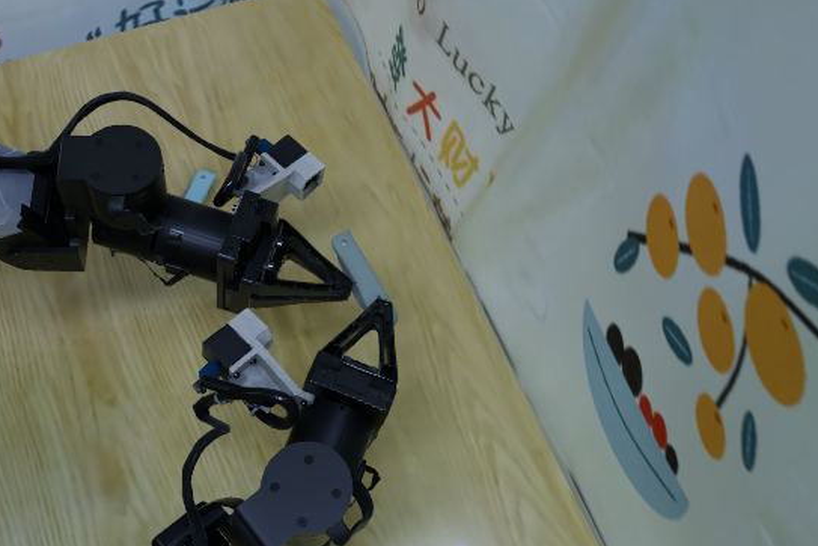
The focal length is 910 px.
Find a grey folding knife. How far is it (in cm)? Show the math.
Pixel: (365, 285)
Opposite edges: (336, 235), (373, 300)
Span in pixels = √((373 - 336)² + (300 - 235)²) = 75 px
Actual span ≈ 6.4 cm
Distance from the camera = focal length · actual span / span in pixels = 910 · 6.4 / 75 = 77.7 cm
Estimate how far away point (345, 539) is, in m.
0.555
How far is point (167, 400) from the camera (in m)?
0.858
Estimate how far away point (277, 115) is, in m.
0.999
